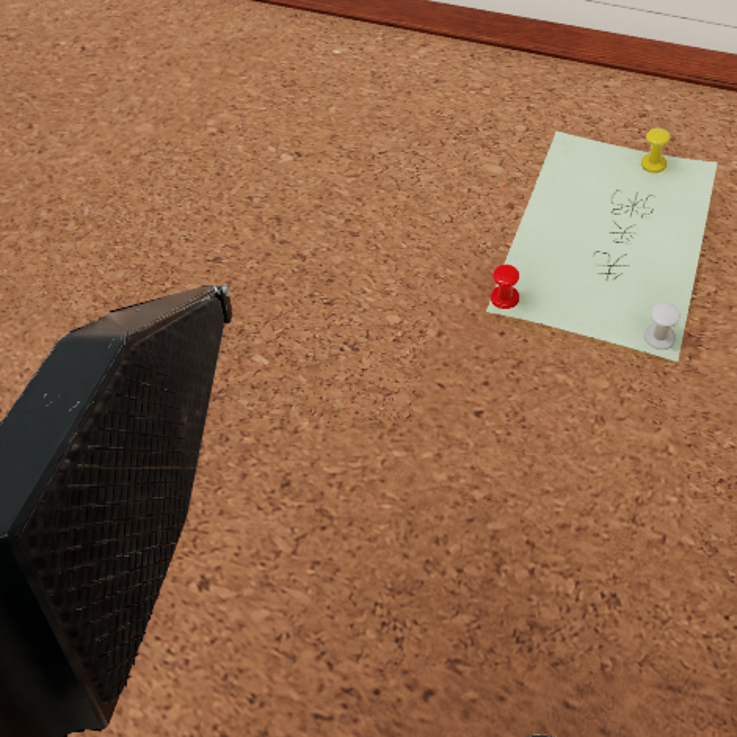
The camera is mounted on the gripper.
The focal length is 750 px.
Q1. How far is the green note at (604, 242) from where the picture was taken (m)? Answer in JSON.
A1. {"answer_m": 0.207}

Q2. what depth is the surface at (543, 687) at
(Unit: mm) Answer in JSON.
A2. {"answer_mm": 152}

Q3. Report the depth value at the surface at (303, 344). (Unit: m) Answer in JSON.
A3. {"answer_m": 0.203}

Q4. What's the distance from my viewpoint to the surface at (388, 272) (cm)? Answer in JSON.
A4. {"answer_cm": 21.3}

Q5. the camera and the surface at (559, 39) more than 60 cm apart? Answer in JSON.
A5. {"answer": false}

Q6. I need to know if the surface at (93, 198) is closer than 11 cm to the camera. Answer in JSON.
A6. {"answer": false}

